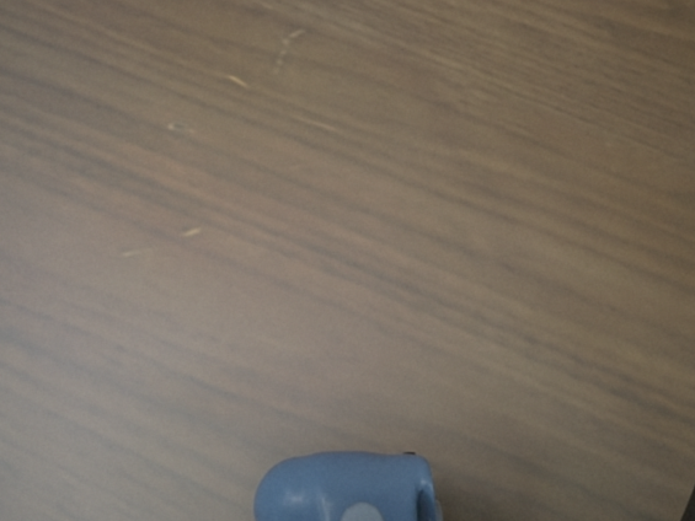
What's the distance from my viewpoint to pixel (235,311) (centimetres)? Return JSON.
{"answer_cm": 20.6}

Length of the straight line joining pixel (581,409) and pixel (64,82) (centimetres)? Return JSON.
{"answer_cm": 18.2}

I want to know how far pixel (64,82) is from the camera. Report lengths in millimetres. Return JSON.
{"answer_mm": 230}

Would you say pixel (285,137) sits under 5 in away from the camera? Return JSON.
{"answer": false}

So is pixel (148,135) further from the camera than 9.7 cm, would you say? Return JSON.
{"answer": true}

